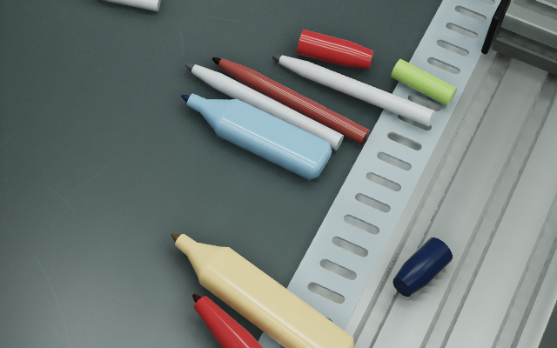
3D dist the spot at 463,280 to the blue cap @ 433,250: 3.1 centimeters
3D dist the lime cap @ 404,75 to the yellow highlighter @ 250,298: 16.1 centimeters
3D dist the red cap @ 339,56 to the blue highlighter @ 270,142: 7.1 centimeters
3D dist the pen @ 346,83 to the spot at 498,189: 9.6 centimeters
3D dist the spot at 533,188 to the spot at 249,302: 16.6 centimeters
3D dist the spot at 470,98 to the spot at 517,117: 2.7 centimeters
